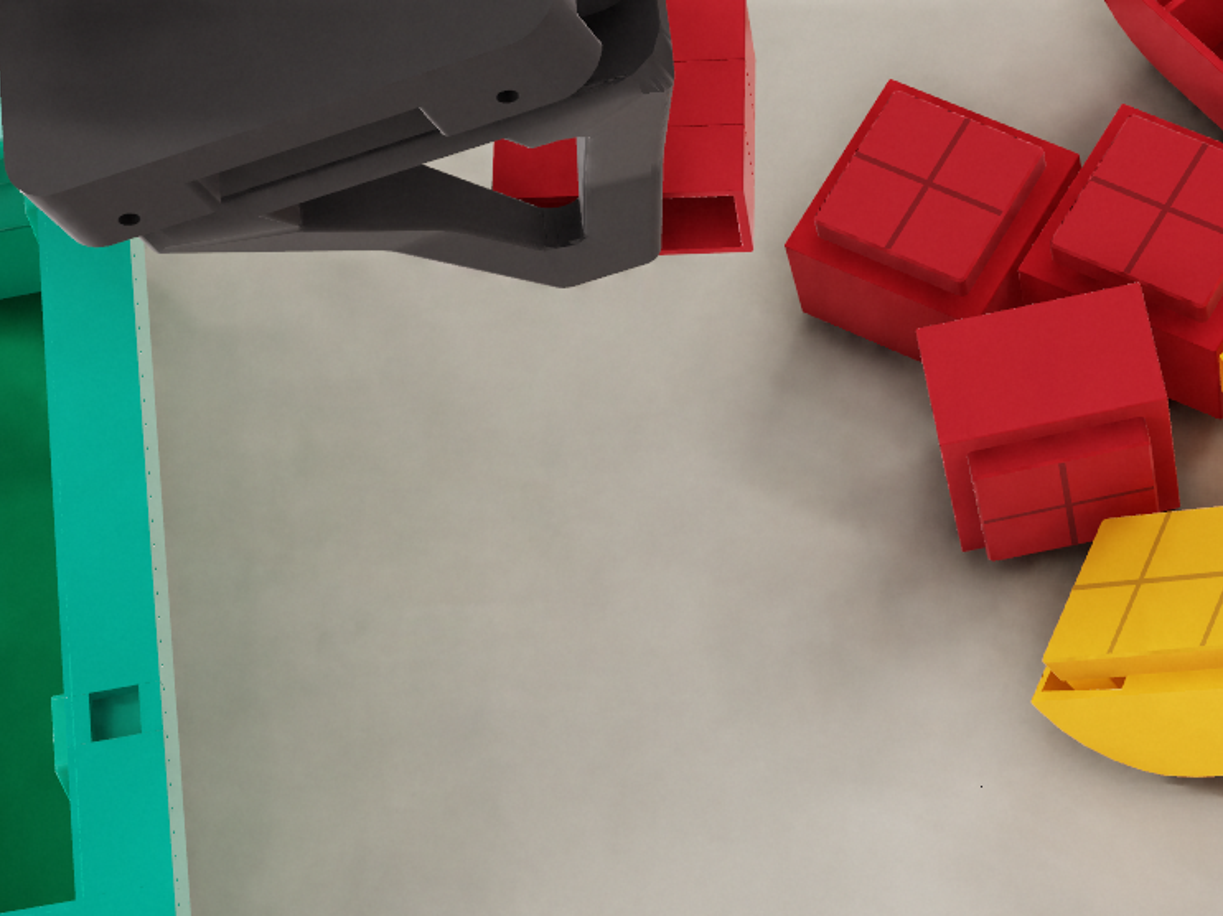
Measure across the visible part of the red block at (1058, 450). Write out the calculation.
Actual size ≈ 3.6 cm
Edge pixels: (1028, 304), (1078, 543)
Size in the image = √((1078 − 1028)² + (543 − 304)²) = 244 px
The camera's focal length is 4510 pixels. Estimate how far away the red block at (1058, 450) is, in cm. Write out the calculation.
Distance = focal length × actual size / size in the image = 4510 × 3.6 / 244 = 66.5 cm
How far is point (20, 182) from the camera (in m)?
0.48
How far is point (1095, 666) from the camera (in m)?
0.61
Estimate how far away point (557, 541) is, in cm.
65.9
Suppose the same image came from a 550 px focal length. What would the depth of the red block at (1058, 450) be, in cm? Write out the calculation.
Distance = focal length × actual size / size in the image = 550 × 3.6 / 244 = 8.1 cm
